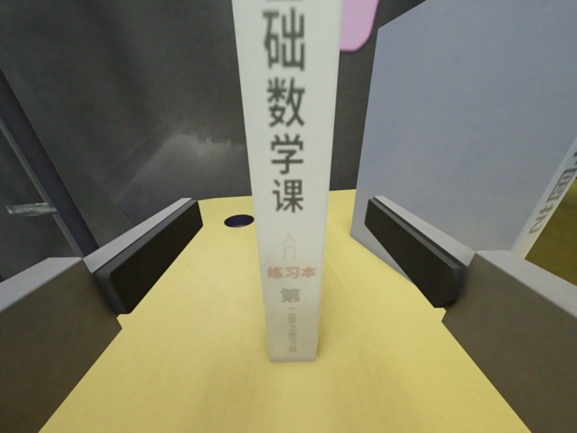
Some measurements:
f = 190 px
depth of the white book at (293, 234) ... 93 millimeters
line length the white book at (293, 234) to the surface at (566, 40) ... 173 millimeters
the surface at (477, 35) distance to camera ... 127 millimeters
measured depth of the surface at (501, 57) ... 119 millimeters
